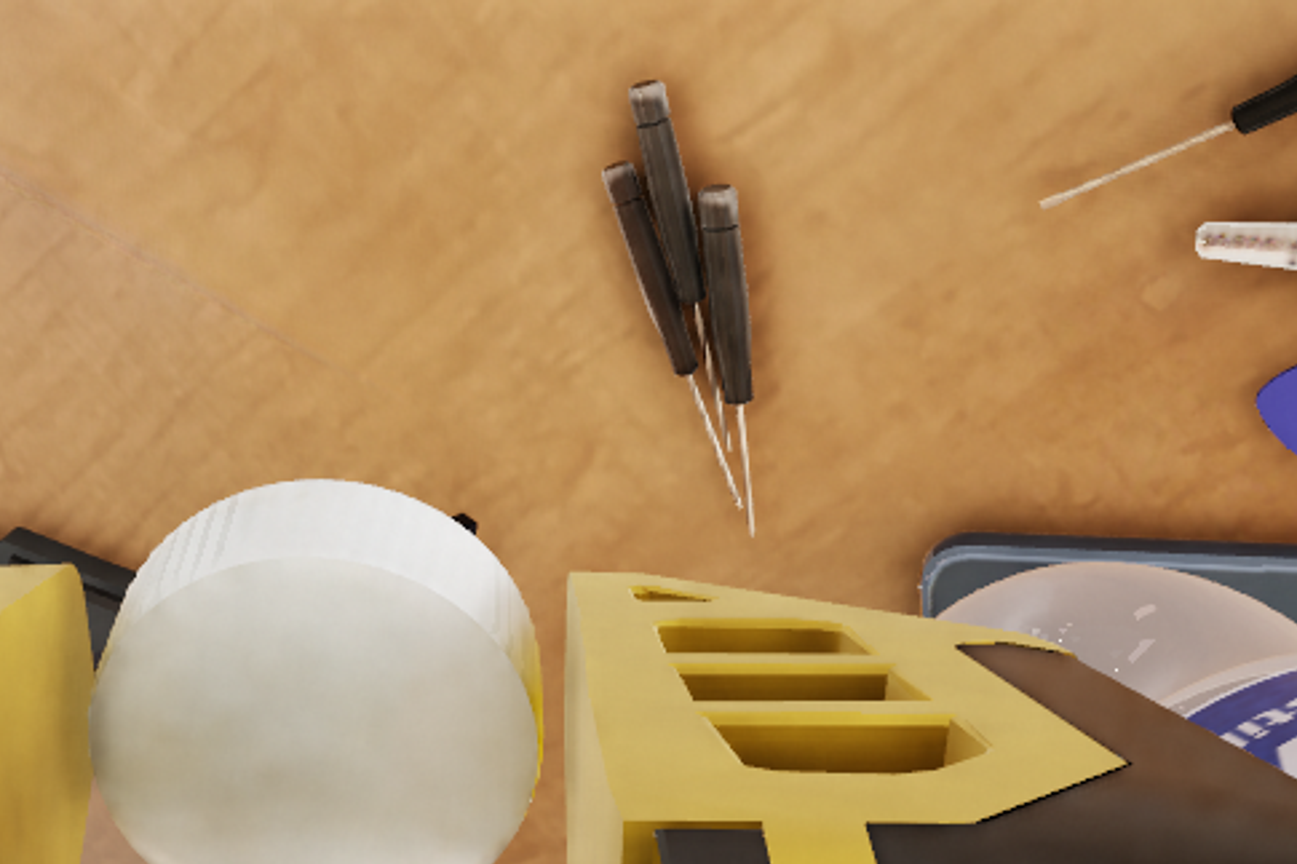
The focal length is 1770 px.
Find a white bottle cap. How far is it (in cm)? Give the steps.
Location: (367, 651)
Edge pixels: (90, 704), (542, 704)
Size in the image = 542 - 90 = 452 px
True size: about 2.9 cm
Distance = focal length * true size / size in the image = 1770 * 2.9 / 452 = 11.4 cm
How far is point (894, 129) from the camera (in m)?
0.350
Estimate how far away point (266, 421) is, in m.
0.441
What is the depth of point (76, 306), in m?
0.446
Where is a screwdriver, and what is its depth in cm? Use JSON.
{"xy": [653, 295], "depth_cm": 37.8}
